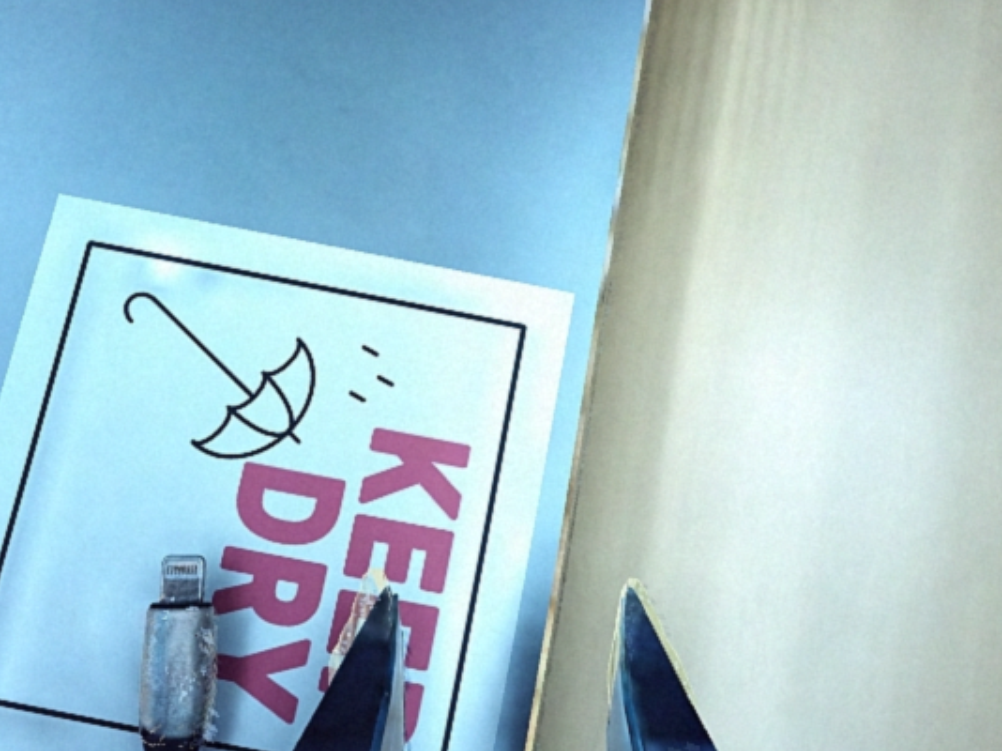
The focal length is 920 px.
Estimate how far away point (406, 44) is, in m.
0.17
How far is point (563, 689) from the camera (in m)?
0.17
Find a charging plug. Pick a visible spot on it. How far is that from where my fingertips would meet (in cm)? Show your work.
Where the fingertips would meet: pixel (502, 617), depth ≈ 12.6 cm
Charging plug: pixel (182, 667), depth ≈ 13.9 cm
Ahead = object depth − fingertip depth = 13.9 − 12.6 = 1.3 cm
Right of the fingertips ≈ -4.8 cm
Down from the fingertips ≈ 1.1 cm
Straight-line distance = √(ahead² + right² + down²) = √(1.3² + (-4.8)² + 1.1²) = 5.1 cm
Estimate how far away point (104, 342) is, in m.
0.15
